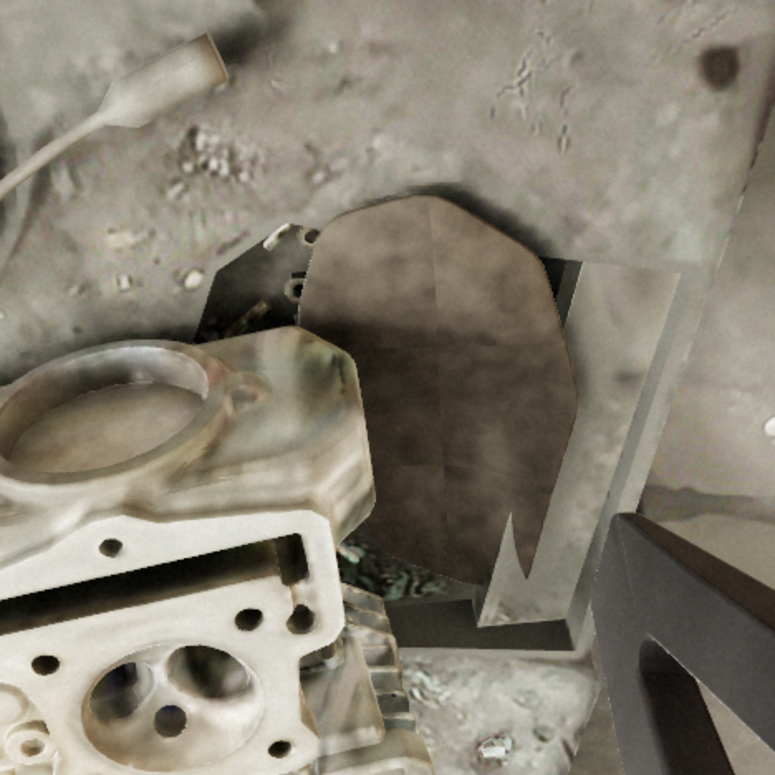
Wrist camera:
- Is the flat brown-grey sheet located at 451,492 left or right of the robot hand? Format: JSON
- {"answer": "right"}
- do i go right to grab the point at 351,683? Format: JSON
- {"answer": true}
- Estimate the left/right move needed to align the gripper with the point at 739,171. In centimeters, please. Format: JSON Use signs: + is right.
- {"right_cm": 12.8}
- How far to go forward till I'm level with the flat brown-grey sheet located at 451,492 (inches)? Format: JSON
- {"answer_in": 7.1}
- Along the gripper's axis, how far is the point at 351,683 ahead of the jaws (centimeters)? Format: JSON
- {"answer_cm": 12.5}
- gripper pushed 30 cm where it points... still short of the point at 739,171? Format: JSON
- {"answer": false}
